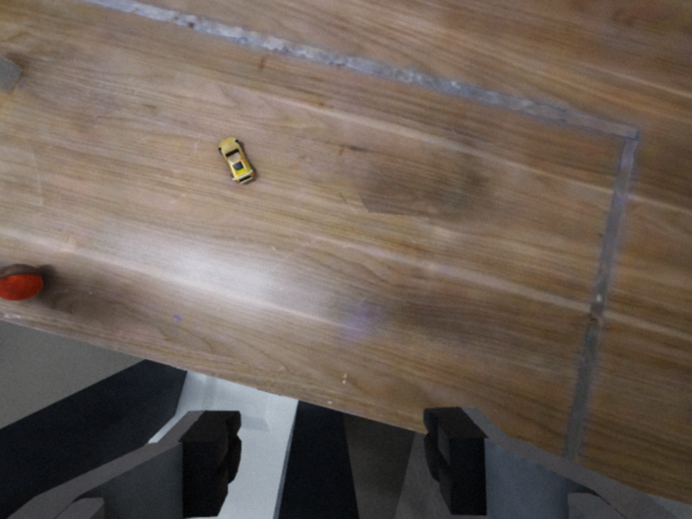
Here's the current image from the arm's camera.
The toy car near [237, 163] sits 34.6 cm from the camera.
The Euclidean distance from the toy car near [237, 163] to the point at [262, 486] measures 95.2 cm.
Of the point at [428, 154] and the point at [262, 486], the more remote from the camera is the point at [262, 486].
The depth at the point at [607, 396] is 39.4 cm.
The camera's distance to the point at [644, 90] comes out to 42.9 cm.
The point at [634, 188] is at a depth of 41.7 cm.
